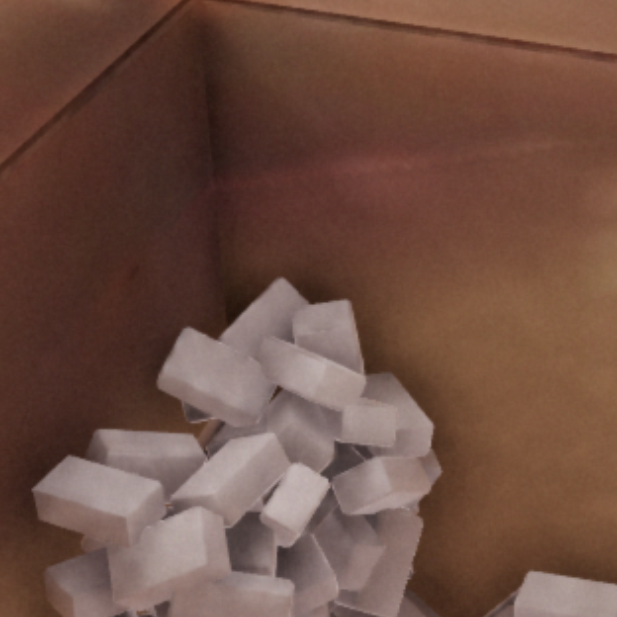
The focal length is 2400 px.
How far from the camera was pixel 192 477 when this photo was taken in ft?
1.08

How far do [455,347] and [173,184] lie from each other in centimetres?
4.9

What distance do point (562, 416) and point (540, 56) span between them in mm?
60

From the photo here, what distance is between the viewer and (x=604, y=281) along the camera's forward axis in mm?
347

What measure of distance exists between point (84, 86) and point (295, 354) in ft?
0.17

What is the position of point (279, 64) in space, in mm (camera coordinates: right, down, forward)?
(-4, -35, 350)

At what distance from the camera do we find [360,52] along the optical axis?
34.3 centimetres

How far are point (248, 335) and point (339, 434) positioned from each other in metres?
0.02

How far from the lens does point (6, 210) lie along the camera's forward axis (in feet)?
1.02

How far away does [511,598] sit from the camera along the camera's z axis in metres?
0.37

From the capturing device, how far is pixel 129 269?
34.6 cm

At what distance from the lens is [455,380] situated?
0.37 meters

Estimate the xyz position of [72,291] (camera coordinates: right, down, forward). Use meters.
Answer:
(-0.032, -0.002, 0.331)

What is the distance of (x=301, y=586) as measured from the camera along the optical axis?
32.9cm

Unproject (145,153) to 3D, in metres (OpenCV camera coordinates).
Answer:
(-0.023, -0.022, 0.344)

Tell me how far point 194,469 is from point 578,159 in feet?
0.23

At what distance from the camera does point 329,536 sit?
0.35 m
